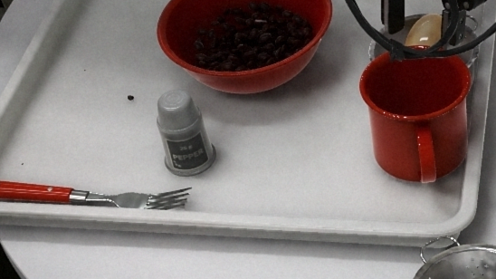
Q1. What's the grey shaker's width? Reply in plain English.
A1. 3.9 cm, roughly.

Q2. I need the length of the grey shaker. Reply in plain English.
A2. About 7.8 cm, I think.

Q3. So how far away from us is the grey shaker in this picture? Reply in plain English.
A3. Looks like 95.4 cm.

